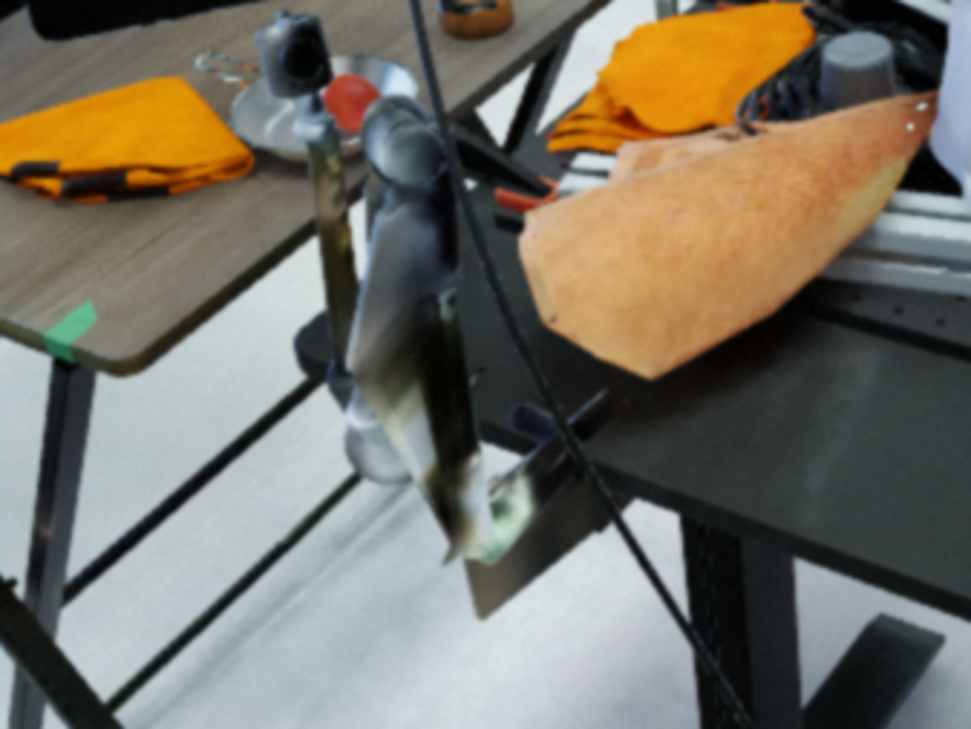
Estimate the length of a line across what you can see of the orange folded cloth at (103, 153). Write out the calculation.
Actual size ≈ 16.0 cm
Endpoints: (4, 181), (221, 121)
Apparent size = √((221 - 4)² + (181 - 121)²) = 225 px
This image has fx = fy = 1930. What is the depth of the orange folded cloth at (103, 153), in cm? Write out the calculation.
Distance from the camera = focal length · actual size / apparent size = 1930 · 16.0 / 225 = 137.2 cm
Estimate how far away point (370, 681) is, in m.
1.93
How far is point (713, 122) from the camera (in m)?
1.20
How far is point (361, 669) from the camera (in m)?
1.94
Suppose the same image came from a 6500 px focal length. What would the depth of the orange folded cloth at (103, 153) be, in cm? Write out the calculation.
Distance from the camera = focal length · actual size / apparent size = 6500 · 16.0 / 225 = 462.2 cm
